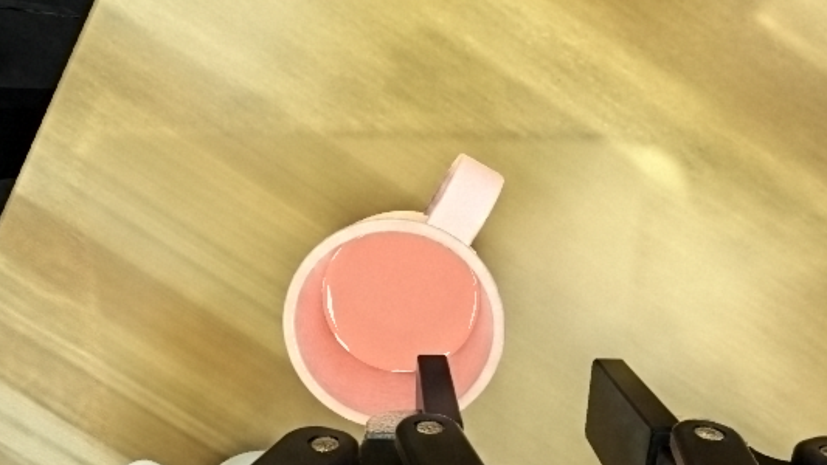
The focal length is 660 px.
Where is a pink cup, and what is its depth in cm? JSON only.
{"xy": [402, 296], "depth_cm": 21.7}
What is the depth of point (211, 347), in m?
0.268
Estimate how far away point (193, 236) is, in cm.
25.5
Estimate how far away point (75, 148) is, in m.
0.250
